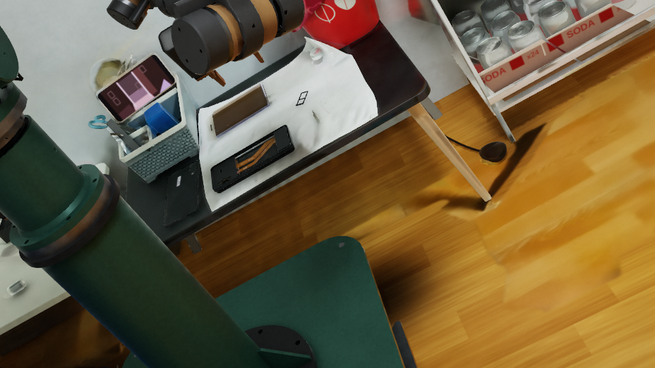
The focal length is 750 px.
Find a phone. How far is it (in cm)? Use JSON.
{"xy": [140, 80], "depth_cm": 170.1}
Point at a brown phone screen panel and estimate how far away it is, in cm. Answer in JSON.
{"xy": [232, 120], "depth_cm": 163.6}
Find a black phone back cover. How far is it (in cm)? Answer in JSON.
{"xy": [178, 189], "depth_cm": 154.4}
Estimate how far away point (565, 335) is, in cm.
123.5
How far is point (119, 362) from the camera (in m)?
1.78
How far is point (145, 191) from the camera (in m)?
1.62
